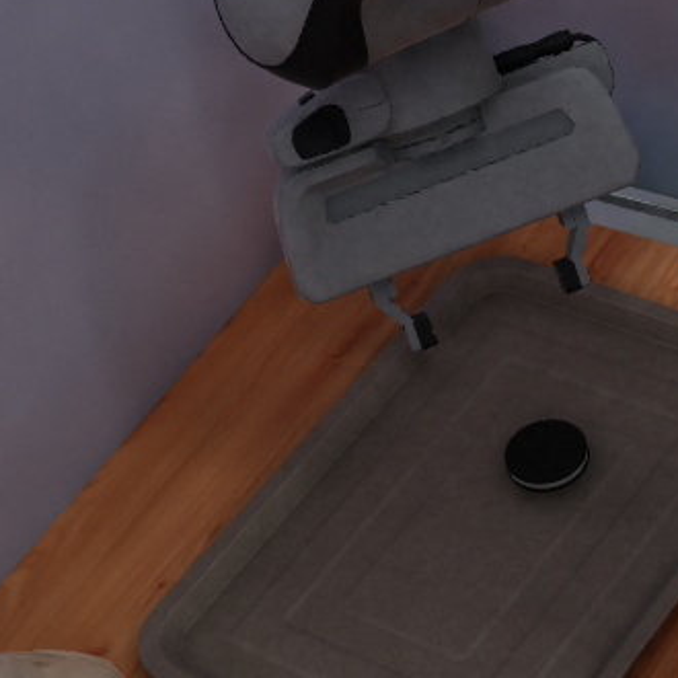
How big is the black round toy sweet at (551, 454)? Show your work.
Physical span ≈ 4.7 cm
Edges: (505, 466), (587, 445)
Apparent span = √((587 - 505)² + (466 - 445)²) = 85 px
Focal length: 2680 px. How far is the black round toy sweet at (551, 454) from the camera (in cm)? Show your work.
Depth = focal length × physical span / apparent span = 2680 × 4.7 / 85 = 148.2 cm
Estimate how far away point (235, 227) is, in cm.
162.4
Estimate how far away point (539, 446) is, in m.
1.50
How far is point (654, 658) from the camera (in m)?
1.39
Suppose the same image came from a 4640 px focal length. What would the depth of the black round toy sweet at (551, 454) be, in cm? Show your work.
Depth = focal length × physical span / apparent span = 4640 × 4.7 / 85 = 256.6 cm
